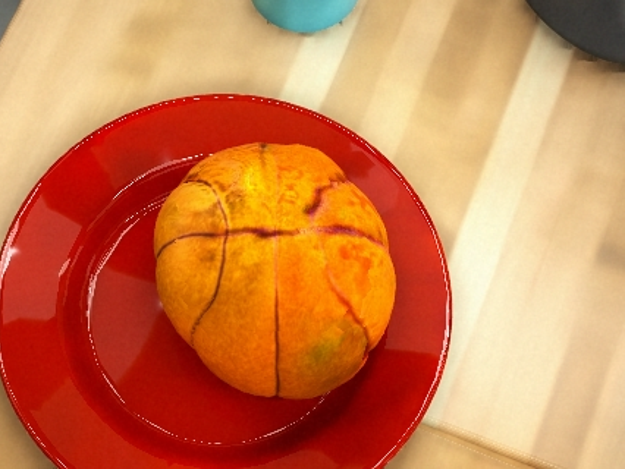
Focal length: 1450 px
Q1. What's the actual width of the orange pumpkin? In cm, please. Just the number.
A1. 13.8

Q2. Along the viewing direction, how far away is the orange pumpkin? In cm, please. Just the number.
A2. 72.8

